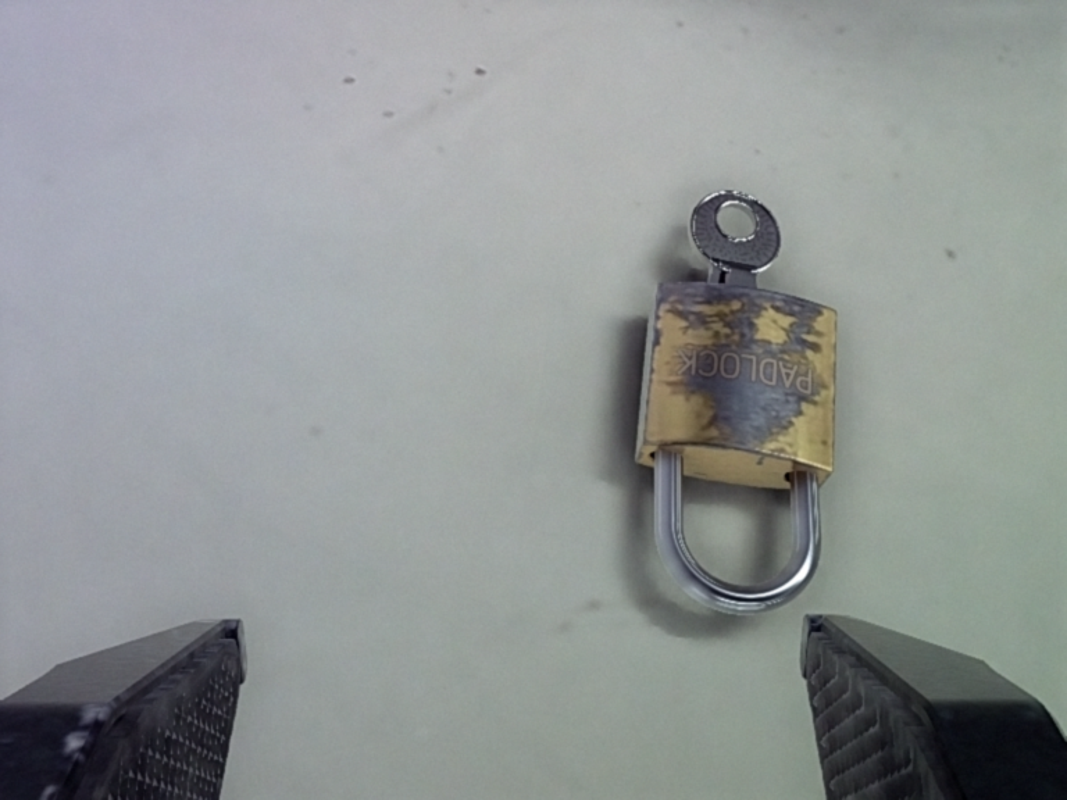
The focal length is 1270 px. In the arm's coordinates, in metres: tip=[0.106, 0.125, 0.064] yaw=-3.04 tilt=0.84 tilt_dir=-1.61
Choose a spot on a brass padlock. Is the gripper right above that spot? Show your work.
Brass padlock: at (738, 379)
Spot straight below the gripper: (464, 737)
Error right in the image ≈ 0.033 m
Error up in the image ≈ 0.043 m
Image right, in the arm's axes = (cos(yaw), sin(yaw)) = (cos(-3.04), sin(-3.04)) = (-0.995, -0.101)
Image up, in the arm's axes = (-sin(yaw), cos(yaw)) = (0.101, -0.995)
Move = error right × image right + error up × image up = 0.033 × (-0.995, -0.101) + 0.043 × (0.101, -0.995) = (-0.028, -0.046) m
New position = tip + move = (0.106, 0.125) + (-0.028, -0.046) = (0.078, 0.079) m
Length of the move = √((-0.028)² + (-0.046)²) = 0.054 m
Lined up (within 0.02 m)? 0.054 ≥ 0.02, so no
